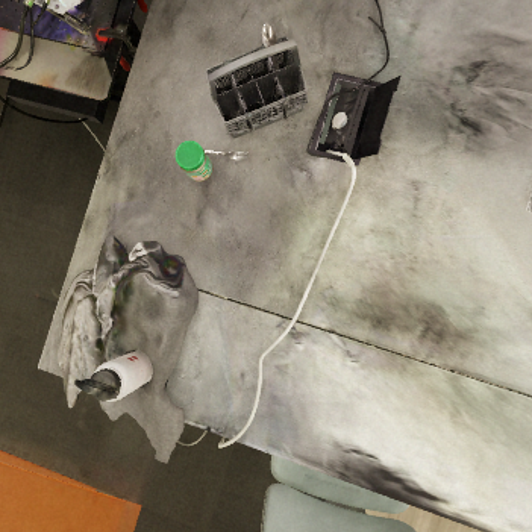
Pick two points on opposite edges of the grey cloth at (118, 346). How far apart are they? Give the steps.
Real span ≈ 34.1 cm
Edges: (60, 340), (180, 353)
Span in the image = √((180 − 60)² + (353 − 340)²) = 121 px
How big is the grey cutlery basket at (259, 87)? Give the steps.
Real span ≈ 22.9 cm
Edges: (215, 104), (301, 69)
Span in the image = √((301 − 215)² + (104 − 69)²) = 93 px
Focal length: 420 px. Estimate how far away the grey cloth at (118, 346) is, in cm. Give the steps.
Depth = focal length × real span / span in the image = 420 × 34.1 / 121 = 118.4 cm
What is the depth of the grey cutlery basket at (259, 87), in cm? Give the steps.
Depth = focal length × real span / span in the image = 420 × 22.9 / 93 = 103.4 cm
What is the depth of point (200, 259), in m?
1.141
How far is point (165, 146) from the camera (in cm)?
116.6
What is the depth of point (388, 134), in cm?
109.0
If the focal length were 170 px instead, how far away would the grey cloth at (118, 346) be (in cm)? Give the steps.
Depth = focal length × real span / span in the image = 170 × 34.1 / 121 = 47.9 cm
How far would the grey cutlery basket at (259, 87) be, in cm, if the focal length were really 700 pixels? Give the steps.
Depth = focal length × real span / span in the image = 700 × 22.9 / 93 = 172.4 cm
